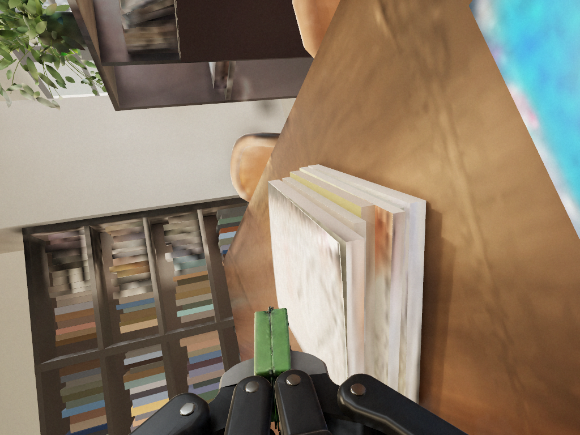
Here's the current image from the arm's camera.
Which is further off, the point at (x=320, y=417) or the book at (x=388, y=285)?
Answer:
the book at (x=388, y=285)
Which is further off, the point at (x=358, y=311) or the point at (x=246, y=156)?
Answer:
the point at (x=246, y=156)
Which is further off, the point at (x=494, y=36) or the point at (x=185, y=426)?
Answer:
the point at (x=494, y=36)
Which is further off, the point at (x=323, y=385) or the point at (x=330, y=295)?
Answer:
the point at (x=330, y=295)
